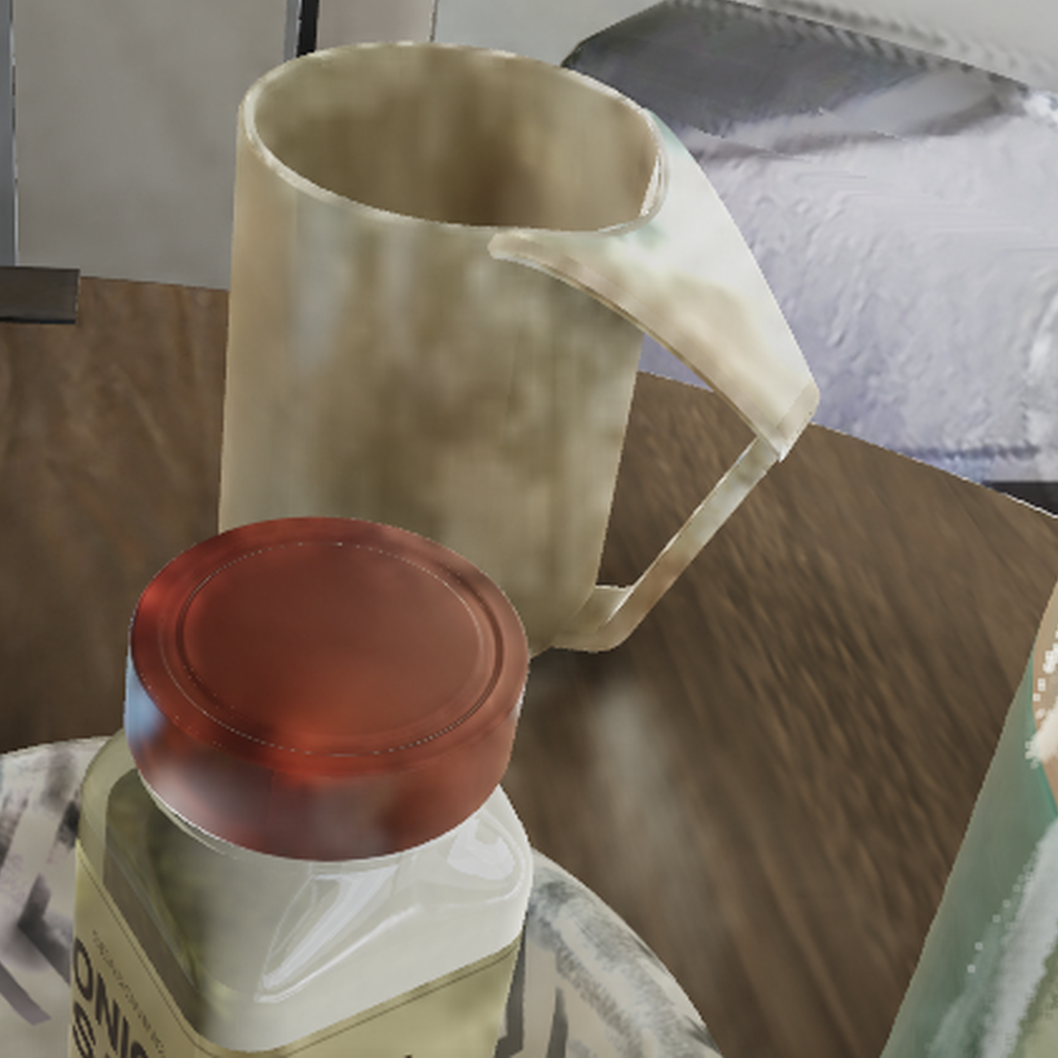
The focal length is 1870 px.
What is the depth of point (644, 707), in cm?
36.7
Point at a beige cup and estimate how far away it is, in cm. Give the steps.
Position in the image: (476, 358)
Opposite edges: (229, 337), (806, 365)
Span in pixels = √((806 - 229)² + (365 - 337)²) = 578 px
Actual span ≈ 10.3 cm
Depth = focal length × actual span / span in pixels = 1870 × 10.3 / 578 = 33.3 cm
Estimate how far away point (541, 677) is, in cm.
37.1
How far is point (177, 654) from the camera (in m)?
0.199
